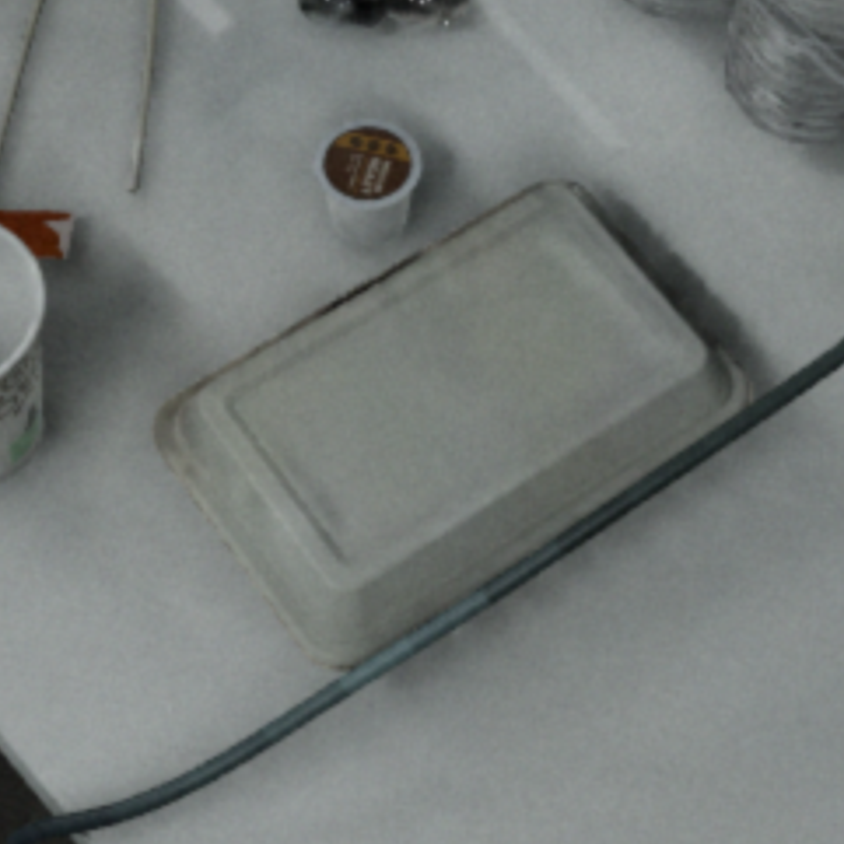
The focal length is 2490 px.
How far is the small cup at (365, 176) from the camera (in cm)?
119.5
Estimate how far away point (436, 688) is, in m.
1.079
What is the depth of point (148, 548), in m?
1.107
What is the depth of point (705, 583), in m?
1.111
